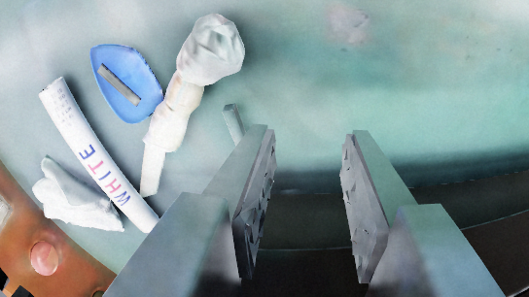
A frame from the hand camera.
fingertips to the white marker, forward component along the tool axis only (centimetres)?

1.4

Q: fingertip offset to the crumpled white cloth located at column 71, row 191 in gripper frame (centimetres)? Use signs: + is left and up and forward.

[+15.7, -5.2, +2.6]

Find the gripper displacement, left-right and up-down in the camera view, that aligns it with the small gray strip located at column 129, row 92. In centimetres, please. Use signs: + is left and up.

[+7.6, +1.4]

Q: how far are the fingertips from the blue plastic pick (centimetres)?

7.2

